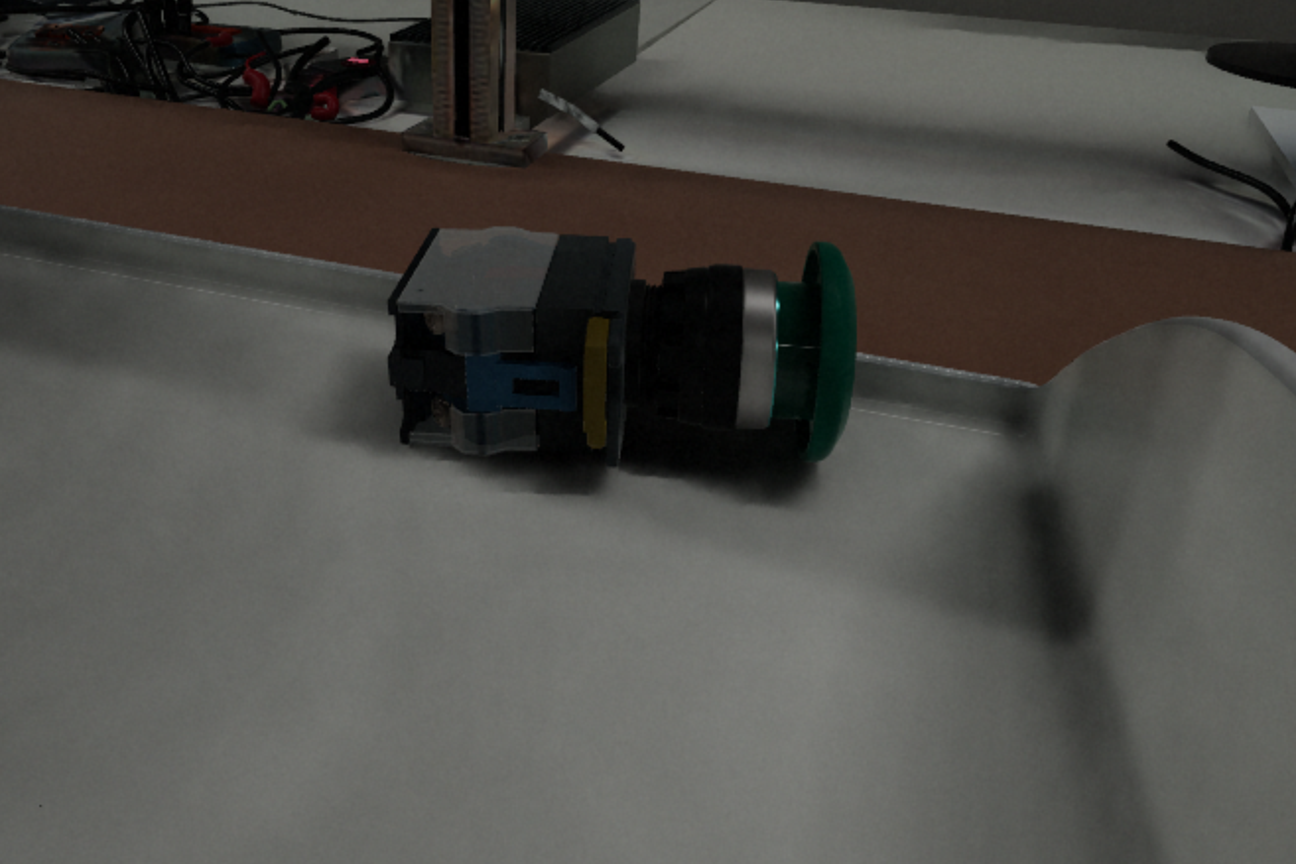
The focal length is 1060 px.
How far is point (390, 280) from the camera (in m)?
0.227
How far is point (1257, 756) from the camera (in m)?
0.102
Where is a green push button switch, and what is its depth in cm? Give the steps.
Location: (469, 378)
Edges: (396, 338), (854, 362)
Size in pixels = sqrt((854 - 396)^2 + (362 - 338)^2) = 459 px
Actual size ≈ 7.8 cm
Distance from the camera = focal length * actual size / size in pixels = 1060 * 7.8 / 459 = 18.0 cm
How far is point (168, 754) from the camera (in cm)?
12.9
